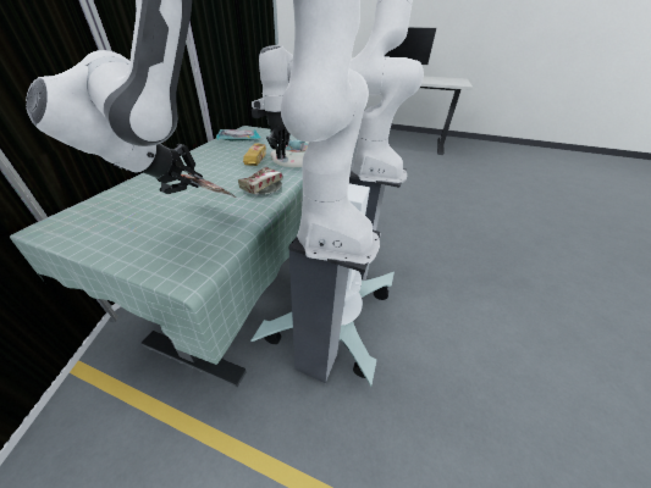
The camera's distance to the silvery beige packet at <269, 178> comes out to 91.7 centimetres.
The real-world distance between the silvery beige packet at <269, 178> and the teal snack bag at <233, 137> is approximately 58.1 centimetres.
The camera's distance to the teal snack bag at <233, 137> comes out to 132.4 centimetres.
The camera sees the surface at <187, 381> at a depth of 105.5 centimetres.
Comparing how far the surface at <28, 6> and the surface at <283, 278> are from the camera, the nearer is the surface at <28, 6>.
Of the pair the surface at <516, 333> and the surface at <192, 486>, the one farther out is the surface at <516, 333>.
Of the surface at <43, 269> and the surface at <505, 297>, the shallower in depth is the surface at <43, 269>.
